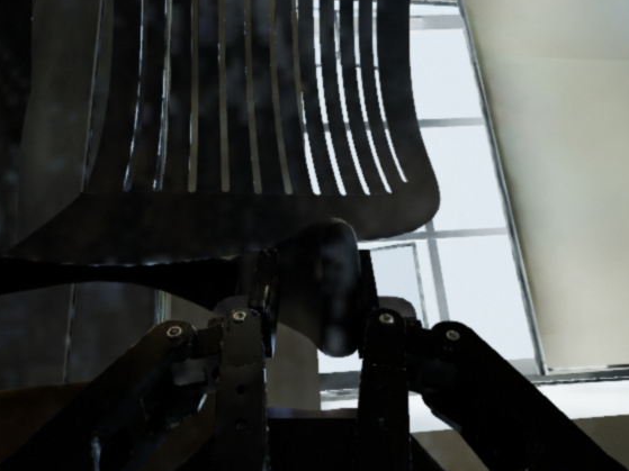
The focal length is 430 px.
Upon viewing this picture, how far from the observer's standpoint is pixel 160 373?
11.6 centimetres

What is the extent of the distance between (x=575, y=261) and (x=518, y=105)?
45.0 centimetres

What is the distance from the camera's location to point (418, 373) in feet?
0.416

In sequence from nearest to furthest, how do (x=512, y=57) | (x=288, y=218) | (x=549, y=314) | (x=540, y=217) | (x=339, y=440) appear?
(x=339, y=440) < (x=288, y=218) < (x=549, y=314) < (x=540, y=217) < (x=512, y=57)

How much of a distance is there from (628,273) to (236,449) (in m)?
1.246

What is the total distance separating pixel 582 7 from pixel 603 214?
0.706 metres

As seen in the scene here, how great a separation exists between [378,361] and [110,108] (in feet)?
1.184

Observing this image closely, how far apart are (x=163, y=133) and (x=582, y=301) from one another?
1008mm

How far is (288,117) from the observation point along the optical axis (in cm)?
40.6

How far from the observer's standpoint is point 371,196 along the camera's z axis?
380mm

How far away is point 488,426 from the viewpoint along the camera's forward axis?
0.111 meters

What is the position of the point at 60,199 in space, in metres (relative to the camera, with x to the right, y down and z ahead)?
(-0.250, -0.036, 0.420)

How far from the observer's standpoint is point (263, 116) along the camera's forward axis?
39.6 cm

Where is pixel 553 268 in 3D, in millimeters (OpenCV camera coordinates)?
(577, 78, 1031)

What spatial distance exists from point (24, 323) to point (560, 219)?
44.37 inches

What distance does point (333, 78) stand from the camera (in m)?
0.449

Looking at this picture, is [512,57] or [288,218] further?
[512,57]

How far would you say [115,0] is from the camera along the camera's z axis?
0.408 meters

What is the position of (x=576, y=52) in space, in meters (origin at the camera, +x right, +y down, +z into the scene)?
(0.782, -0.548, 1.260)

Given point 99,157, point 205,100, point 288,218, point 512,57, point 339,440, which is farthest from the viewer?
point 512,57

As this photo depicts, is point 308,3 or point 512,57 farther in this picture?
point 512,57

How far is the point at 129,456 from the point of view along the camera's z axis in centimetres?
11.2

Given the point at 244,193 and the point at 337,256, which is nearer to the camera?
the point at 337,256
